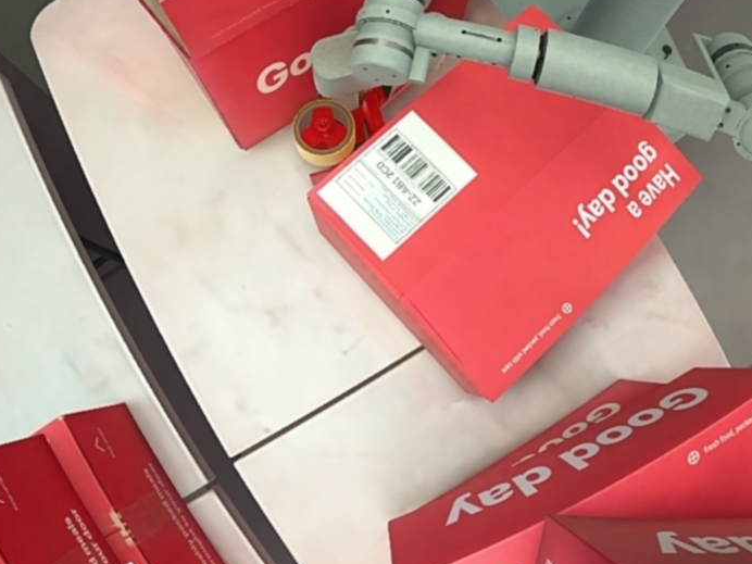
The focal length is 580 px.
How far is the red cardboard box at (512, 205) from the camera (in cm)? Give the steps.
Physical span ≈ 31.8 cm
Endpoints: (415, 98), (596, 298)
Span in pixels = √((596 - 415)² + (298 - 98)²) = 270 px
Depth = focal length · physical span / span in pixels = 580 · 31.8 / 270 = 68.3 cm
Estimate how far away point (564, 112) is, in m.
0.66
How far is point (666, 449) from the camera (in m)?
0.43
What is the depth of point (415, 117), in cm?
66.3
